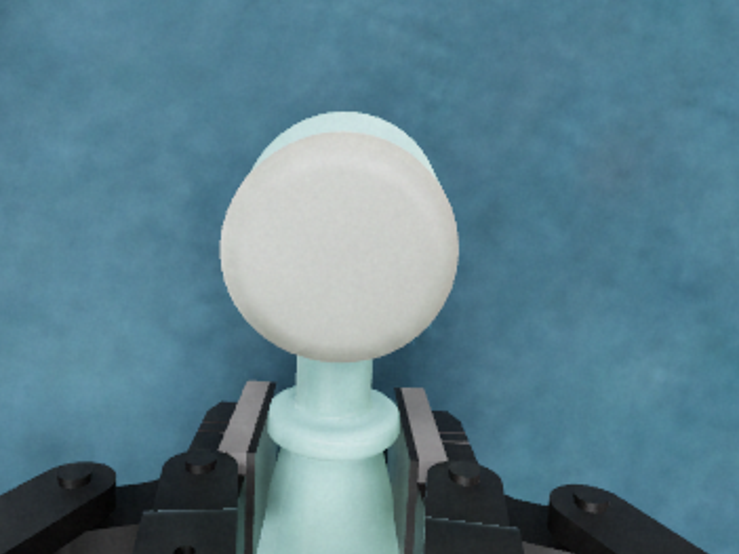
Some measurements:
How far away from the viewer does the green hammer at pixel (365, 239) sit? Give it in inches.
=> 3.7 inches
How far are the point at (24, 548) and the green hammer at pixel (365, 239) from each other? Give it in inches.
=> 2.4 inches
Check whether the distance from the camera to the point at (161, 310) exceeds 5 inches. Answer yes or no.
=> yes
Estimate how far from the lens the point at (302, 424) is. Give it in inches.
=> 5.2 inches
Looking at this photo, what's the depth of the point at (314, 428)? Give it in inches.
=> 5.2 inches
Is the point at (24, 548) in excess of 5.1 inches from the lens? Answer yes or no.
=> no
Which is farther away in this picture, the point at (571, 222) or the point at (260, 405)?
=> the point at (571, 222)
Guess how far the point at (628, 190) is from the lens. Give it in inches.
=> 7.2 inches
